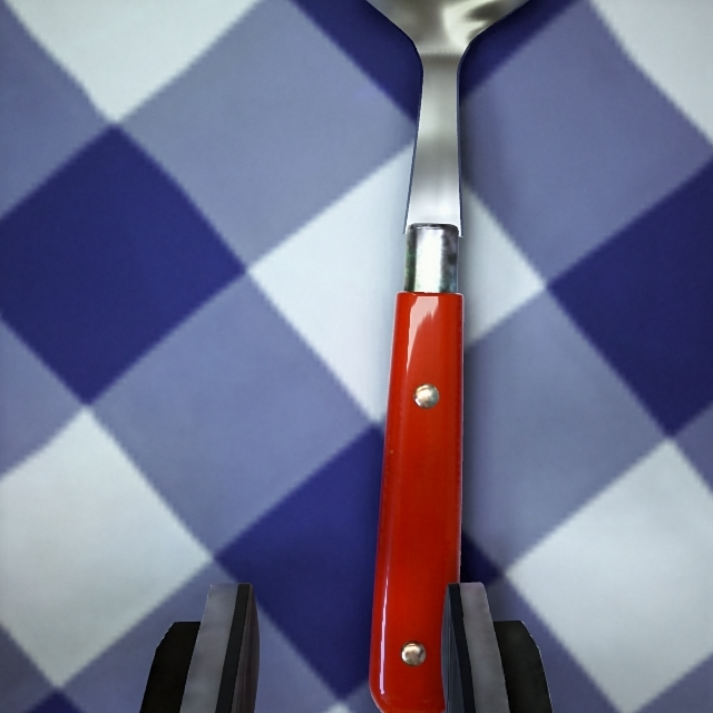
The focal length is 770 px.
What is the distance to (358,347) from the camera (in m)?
0.157

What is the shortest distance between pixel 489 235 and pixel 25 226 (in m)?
0.094

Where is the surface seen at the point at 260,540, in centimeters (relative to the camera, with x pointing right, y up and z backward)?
(-2.0, -3.9, -16.0)

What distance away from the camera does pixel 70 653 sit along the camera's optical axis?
16.2cm

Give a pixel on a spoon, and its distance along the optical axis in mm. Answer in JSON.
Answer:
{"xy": [427, 368], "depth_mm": 145}

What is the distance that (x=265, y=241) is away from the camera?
156 millimetres

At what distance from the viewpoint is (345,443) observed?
6.24 inches

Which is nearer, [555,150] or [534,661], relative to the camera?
[534,661]

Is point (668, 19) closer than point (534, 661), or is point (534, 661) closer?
point (534, 661)

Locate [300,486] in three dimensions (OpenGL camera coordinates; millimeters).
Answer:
(-12, -27, -159)

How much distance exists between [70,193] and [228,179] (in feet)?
0.106

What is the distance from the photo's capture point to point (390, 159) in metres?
0.154

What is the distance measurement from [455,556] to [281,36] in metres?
0.108

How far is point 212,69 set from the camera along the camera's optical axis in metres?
0.154

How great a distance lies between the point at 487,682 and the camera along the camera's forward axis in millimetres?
110

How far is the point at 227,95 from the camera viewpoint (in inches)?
6.06

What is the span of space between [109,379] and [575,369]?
3.77 inches
